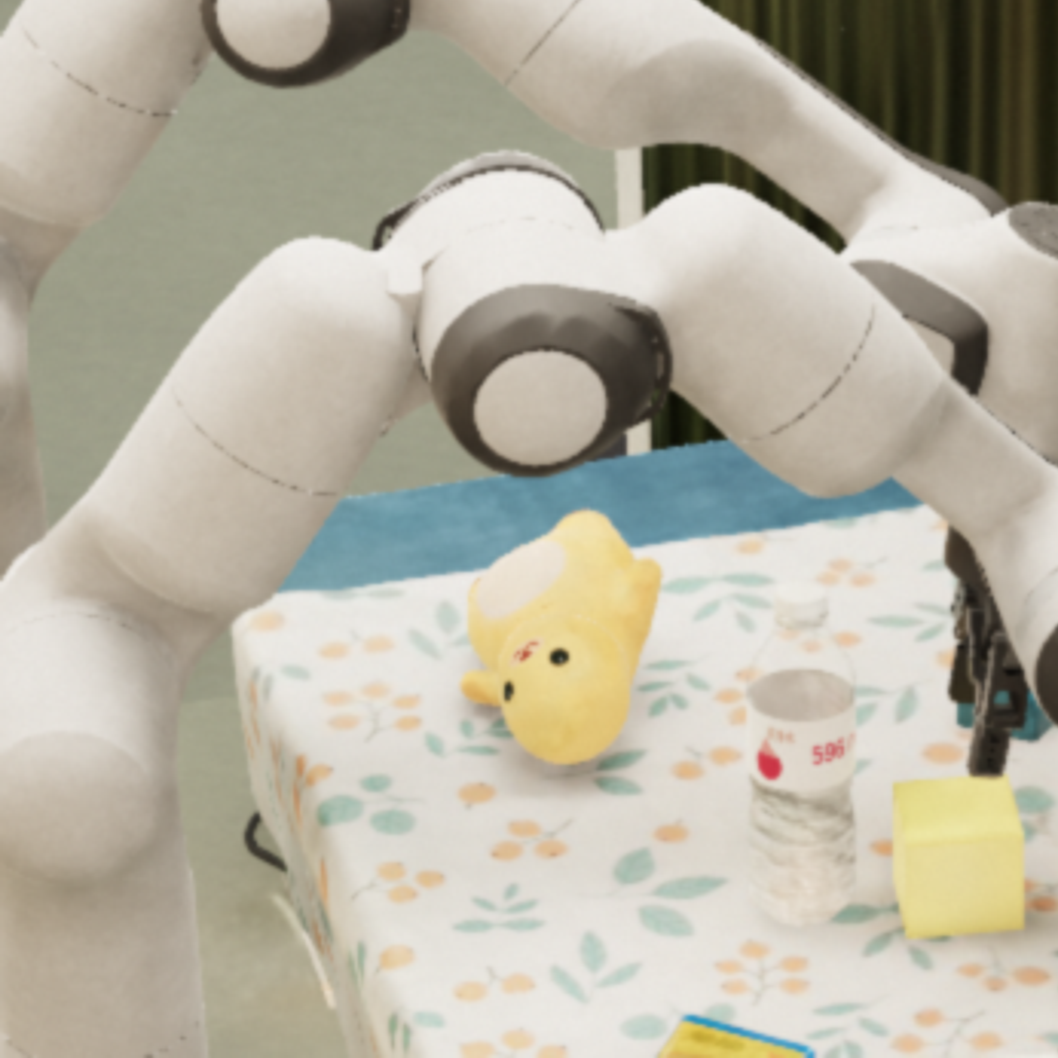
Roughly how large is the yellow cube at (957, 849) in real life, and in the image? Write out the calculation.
Real size ≈ 9.7 cm
Opposite edges: (954, 776), (962, 934)
Size in the image = sqrt((962 - 954)^2 + (934 - 776)^2) = 158 px
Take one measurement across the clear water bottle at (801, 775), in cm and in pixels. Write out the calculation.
Real size ≈ 6.2 cm
Opposite edges: (749, 775), (853, 775)
Size in the image = 853 - 749 = 104 px
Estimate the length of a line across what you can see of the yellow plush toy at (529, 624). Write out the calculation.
Real size ≈ 11.9 cm
Opposite edges: (467, 608), (638, 654)
Size in the image = sqrt((638 - 467)^2 + (654 - 608)^2) = 177 px
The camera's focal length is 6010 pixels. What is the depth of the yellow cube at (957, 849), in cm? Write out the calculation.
Depth = focal length * real size / size in the image = 6010 * 9.7 / 158 = 369.0 cm
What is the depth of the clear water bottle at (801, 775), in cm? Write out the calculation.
Depth = focal length * real size / size in the image = 6010 * 6.2 / 104 = 358.3 cm
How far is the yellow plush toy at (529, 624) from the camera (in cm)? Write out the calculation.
Depth = focal length * real size / size in the image = 6010 * 11.9 / 177 = 404.1 cm
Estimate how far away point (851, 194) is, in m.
3.584
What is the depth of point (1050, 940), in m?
3.610
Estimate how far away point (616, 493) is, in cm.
413.1
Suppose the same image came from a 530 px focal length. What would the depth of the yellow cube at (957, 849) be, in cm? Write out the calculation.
Depth = focal length * real size / size in the image = 530 * 9.7 / 158 = 32.5 cm
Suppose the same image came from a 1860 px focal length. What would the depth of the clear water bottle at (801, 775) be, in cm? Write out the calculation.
Depth = focal length * real size / size in the image = 1860 * 6.2 / 104 = 110.9 cm
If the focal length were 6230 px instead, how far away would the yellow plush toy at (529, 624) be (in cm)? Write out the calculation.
Depth = focal length * real size / size in the image = 6230 * 11.9 / 177 = 418.9 cm
